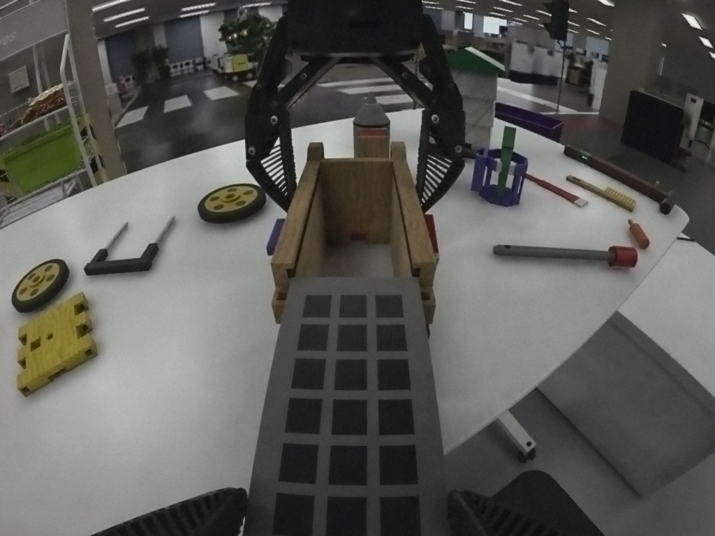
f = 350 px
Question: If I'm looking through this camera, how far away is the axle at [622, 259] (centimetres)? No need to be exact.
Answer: 27

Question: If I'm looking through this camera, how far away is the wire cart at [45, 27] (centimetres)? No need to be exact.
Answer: 79

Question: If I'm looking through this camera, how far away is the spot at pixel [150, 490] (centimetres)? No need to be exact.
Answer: 14

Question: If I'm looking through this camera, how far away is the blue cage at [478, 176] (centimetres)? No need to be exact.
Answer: 37

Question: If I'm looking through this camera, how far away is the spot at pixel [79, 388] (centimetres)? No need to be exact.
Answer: 19

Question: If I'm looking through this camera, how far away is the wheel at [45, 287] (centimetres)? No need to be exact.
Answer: 25

